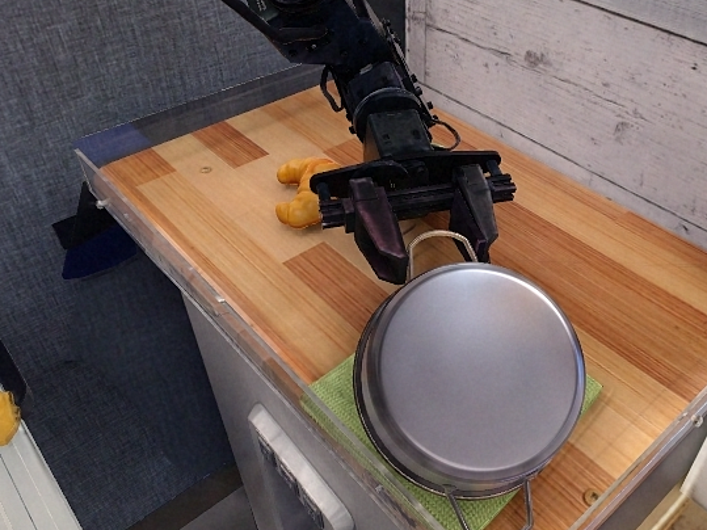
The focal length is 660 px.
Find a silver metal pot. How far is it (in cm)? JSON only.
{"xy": [480, 388], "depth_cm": 25.3}
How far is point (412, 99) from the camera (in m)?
0.35
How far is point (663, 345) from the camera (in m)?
0.34
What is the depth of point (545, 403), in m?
0.25
